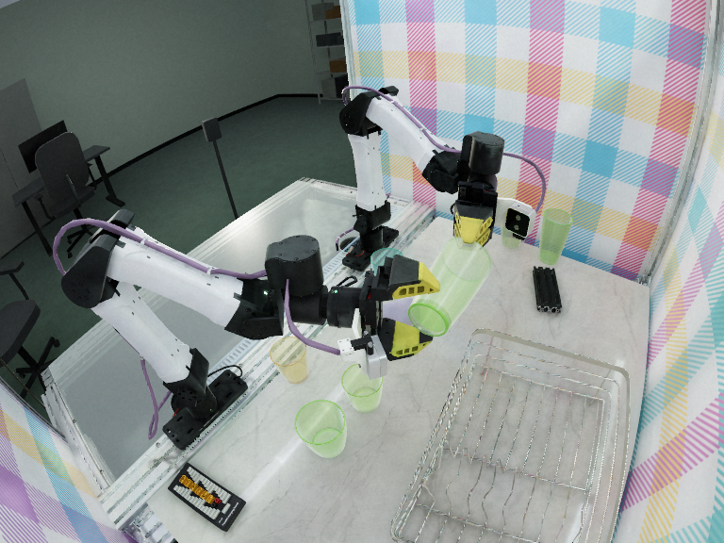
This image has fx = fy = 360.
[request] need distance the wide green cup at column 313, row 429 to the silver wire dish rack at column 617, row 368
Measure in cm. Number only.
[reply] 56.1
[request] need distance the spot at pixel column 371, row 233 to the large green cup at column 433, row 310
Measure in cm. Number only.
[reply] 53.5
[request] need distance the tall yellow green container at column 555, row 220 to the black slotted bar at column 546, row 293
Measure in cm. Number only.
[reply] 22.9
[request] need distance the orange cup at column 283, row 357 to the spot at pixel column 202, row 385
Measure in cm. Number only.
[reply] 19.8
